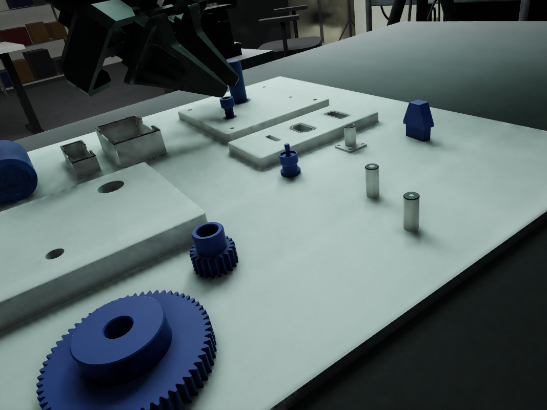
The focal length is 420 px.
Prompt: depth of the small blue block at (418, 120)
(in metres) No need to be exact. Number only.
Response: 0.30

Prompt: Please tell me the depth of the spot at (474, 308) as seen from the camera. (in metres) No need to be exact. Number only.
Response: 0.17

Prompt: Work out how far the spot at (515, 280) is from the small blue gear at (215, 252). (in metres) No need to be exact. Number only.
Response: 0.13

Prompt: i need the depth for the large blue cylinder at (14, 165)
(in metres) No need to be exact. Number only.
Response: 0.31

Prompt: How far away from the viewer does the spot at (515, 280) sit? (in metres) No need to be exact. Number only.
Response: 0.18

